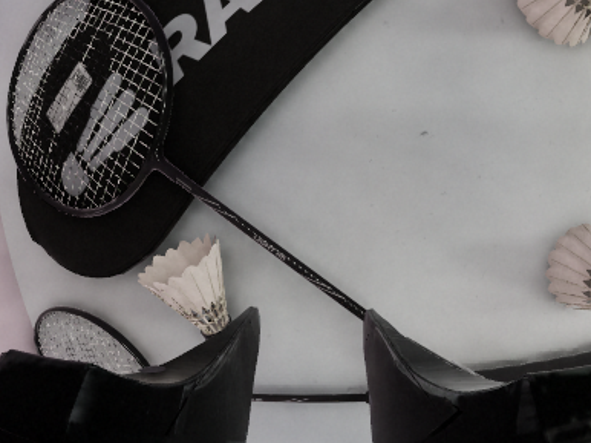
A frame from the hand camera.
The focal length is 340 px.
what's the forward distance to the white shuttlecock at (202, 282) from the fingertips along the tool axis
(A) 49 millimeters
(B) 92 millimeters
A
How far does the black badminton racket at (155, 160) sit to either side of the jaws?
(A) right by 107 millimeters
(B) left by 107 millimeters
B
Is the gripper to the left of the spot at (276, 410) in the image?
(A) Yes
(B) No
B
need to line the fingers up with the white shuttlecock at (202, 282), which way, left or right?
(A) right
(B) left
B
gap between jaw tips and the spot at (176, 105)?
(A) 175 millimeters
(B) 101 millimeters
A
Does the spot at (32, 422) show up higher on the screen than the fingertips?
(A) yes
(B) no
B
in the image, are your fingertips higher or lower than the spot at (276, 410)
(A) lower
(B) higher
B
